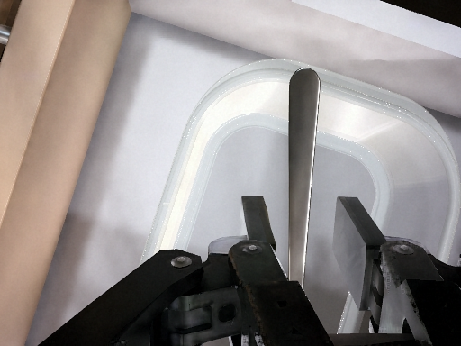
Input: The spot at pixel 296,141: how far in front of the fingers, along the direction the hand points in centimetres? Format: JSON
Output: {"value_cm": 5.4}
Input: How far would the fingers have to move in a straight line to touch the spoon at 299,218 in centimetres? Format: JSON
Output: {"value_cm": 5.6}
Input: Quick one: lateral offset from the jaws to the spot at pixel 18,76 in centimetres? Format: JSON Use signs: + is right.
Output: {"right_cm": -9.7}
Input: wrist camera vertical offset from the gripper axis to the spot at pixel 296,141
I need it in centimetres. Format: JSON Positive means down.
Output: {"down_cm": -1.3}
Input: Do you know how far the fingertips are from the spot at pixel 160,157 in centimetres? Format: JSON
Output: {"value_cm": 11.6}
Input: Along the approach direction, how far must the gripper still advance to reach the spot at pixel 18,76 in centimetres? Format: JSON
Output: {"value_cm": 2.1}
